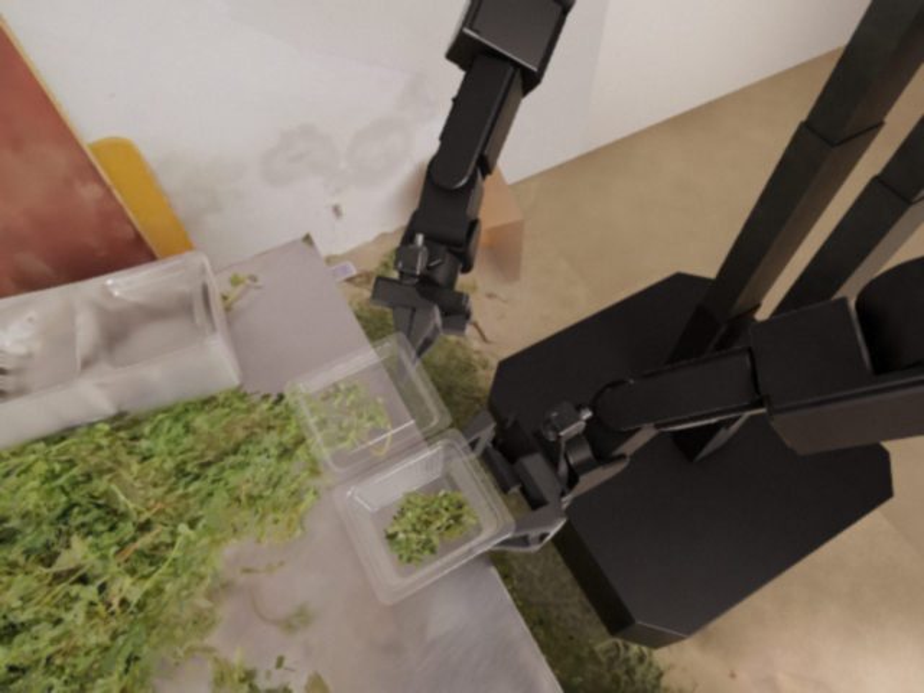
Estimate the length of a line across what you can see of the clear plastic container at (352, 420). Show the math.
Actual size ≈ 13.0 cm
Edges: (304, 436), (427, 375)
Size in the image = √((427 − 304)² + (436 − 375)²) = 137 px
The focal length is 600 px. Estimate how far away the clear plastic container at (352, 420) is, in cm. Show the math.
Depth = focal length × actual size ÷ size in the image = 600 × 13.0 ÷ 137 = 56.9 cm
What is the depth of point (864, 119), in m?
0.598
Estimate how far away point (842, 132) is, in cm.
59.6
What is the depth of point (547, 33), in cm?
64.3
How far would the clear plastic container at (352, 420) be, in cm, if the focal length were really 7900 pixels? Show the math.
Depth = focal length × actual size ÷ size in the image = 7900 × 13.0 ÷ 137 = 749.6 cm
